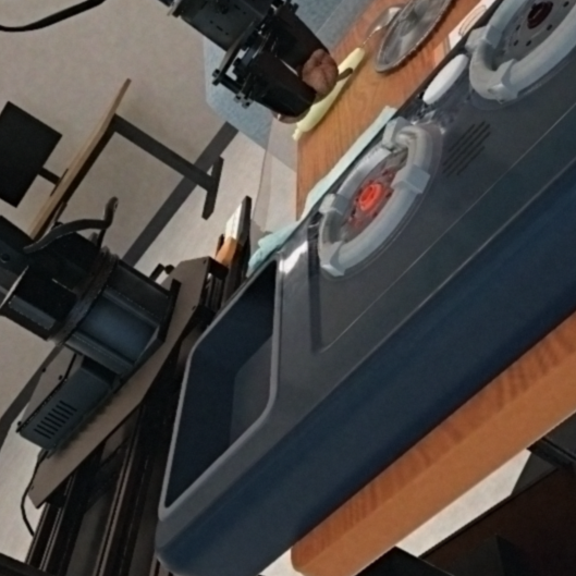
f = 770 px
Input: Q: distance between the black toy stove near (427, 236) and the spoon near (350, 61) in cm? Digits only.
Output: 40
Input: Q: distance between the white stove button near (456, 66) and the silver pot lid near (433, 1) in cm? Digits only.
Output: 24
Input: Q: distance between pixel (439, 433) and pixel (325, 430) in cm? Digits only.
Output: 5
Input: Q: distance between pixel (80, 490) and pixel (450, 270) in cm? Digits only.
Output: 60
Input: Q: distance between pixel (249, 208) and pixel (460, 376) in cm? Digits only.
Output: 50
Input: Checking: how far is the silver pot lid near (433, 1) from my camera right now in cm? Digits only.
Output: 59
